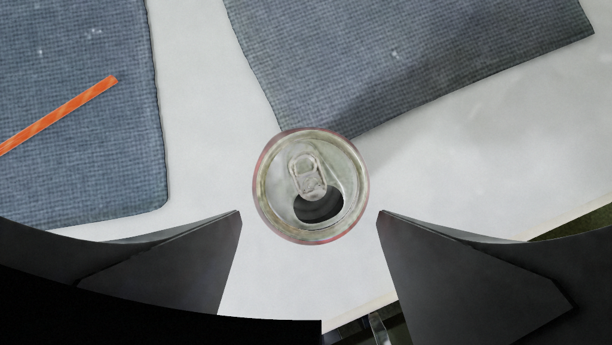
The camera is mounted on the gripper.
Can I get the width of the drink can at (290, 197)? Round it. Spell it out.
six centimetres
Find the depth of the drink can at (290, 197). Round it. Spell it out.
thirteen centimetres
